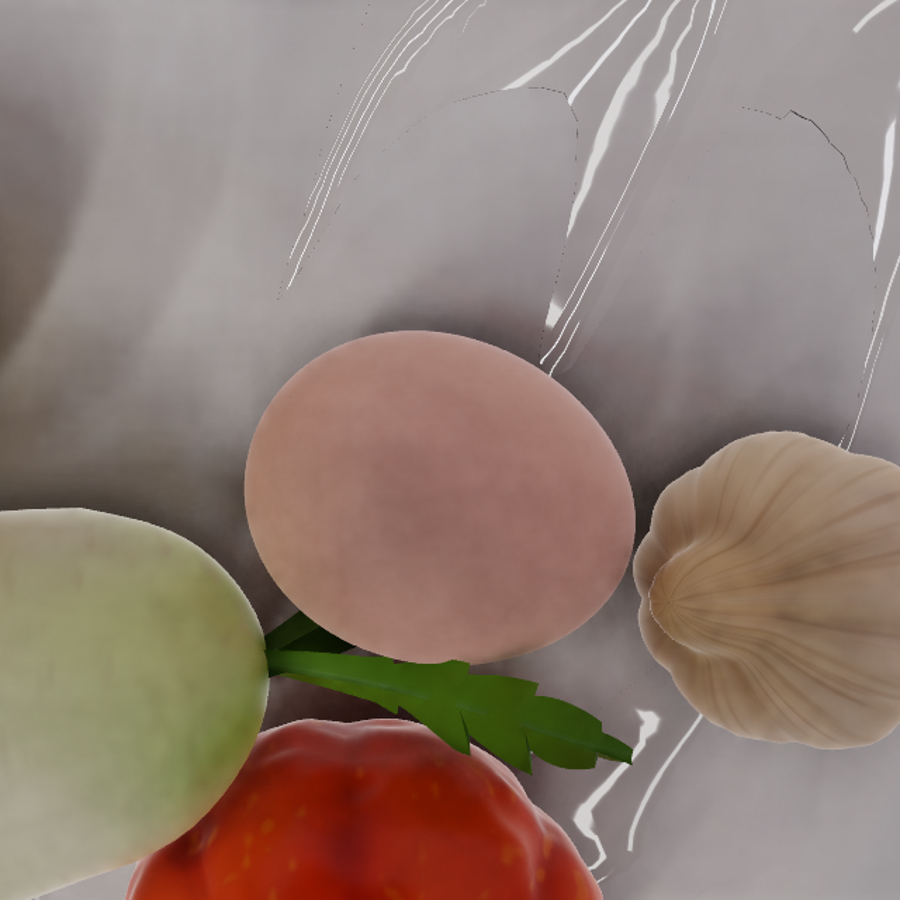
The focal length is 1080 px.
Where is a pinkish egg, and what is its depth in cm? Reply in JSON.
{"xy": [433, 498], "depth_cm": 13.0}
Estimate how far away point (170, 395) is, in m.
0.17
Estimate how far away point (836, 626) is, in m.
0.14
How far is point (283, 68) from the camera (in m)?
0.16
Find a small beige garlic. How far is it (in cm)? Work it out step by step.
Location: (845, 549)
Opposite edges: (753, 738), (845, 450)
Apparent size = √((845 − 753)² + (738 − 450)²) = 302 px
True size ≈ 4.3 cm
Distance = focal length × true size / apparent size = 1080 × 4.3 / 302 = 15.4 cm
